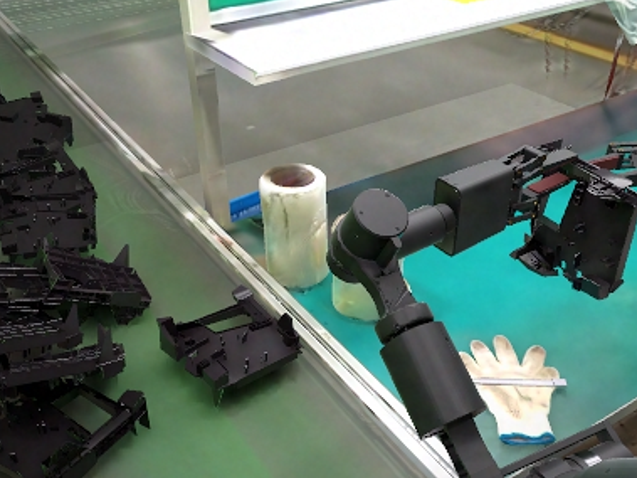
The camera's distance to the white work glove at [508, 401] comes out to 105 cm.
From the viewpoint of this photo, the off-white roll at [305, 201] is 121 cm away.
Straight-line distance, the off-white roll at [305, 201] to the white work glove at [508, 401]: 46 cm.
